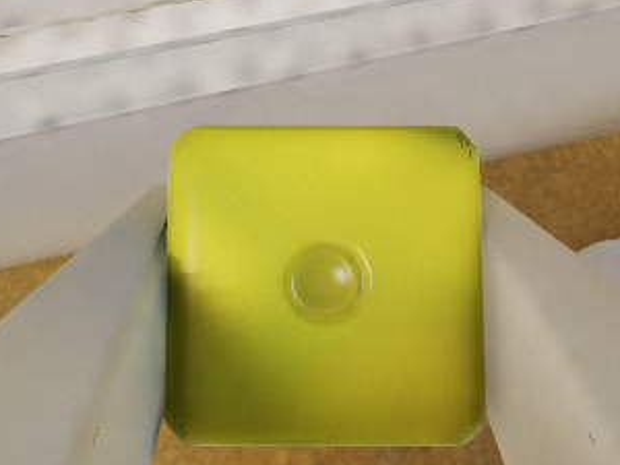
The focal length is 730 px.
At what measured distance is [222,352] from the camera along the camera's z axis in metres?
0.079

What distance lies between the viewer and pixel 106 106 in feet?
0.590

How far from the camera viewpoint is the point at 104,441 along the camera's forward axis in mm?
55

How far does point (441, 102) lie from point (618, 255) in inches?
4.55

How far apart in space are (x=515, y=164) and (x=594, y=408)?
0.373 metres

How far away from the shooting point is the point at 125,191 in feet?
0.895

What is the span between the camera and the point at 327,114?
228mm

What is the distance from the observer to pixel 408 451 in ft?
1.307

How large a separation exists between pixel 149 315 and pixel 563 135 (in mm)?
346

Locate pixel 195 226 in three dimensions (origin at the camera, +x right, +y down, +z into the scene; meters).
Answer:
(-0.013, -0.001, 0.080)

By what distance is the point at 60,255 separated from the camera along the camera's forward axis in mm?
401

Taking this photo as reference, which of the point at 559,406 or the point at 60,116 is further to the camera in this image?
the point at 60,116

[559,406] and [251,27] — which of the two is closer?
[559,406]

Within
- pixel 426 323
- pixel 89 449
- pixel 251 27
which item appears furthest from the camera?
pixel 251 27

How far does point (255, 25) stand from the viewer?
6.98 inches

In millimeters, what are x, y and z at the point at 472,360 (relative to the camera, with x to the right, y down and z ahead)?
(17, 14, 80)

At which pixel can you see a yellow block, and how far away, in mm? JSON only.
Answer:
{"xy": [373, 224], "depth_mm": 80}
